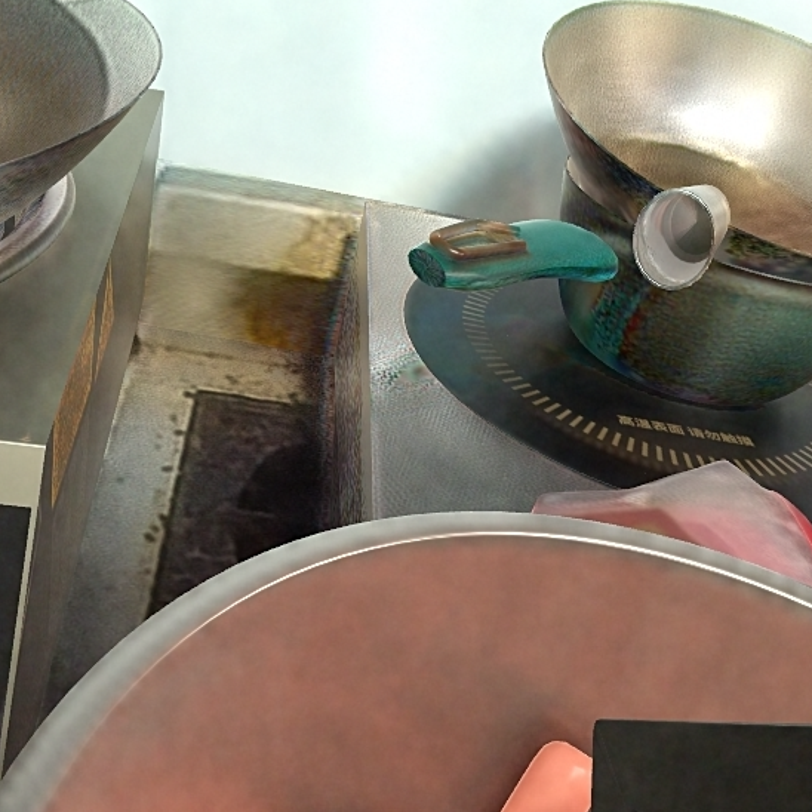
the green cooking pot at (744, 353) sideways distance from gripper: right 22.5 centimetres
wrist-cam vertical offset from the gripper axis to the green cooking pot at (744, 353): up 5.1 centimetres
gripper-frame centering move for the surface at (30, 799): left 4.3 centimetres, then down 2.1 centimetres
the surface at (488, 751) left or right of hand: right
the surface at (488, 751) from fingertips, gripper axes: right 5.6 centimetres, then down 5.8 centimetres, then forward 14.2 centimetres
